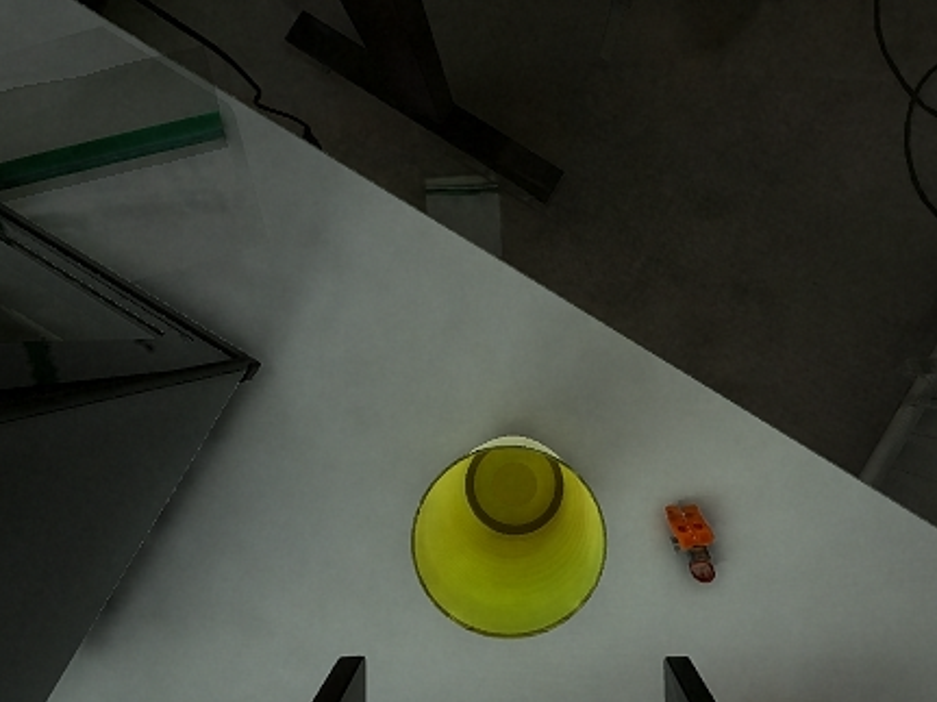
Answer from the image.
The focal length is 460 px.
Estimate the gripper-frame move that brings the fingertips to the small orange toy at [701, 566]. 10.2 cm to the right, then 1.9 cm down, then 11.0 cm forward
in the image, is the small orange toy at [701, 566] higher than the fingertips yes
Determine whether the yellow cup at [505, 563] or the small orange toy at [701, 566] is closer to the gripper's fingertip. yellow cup
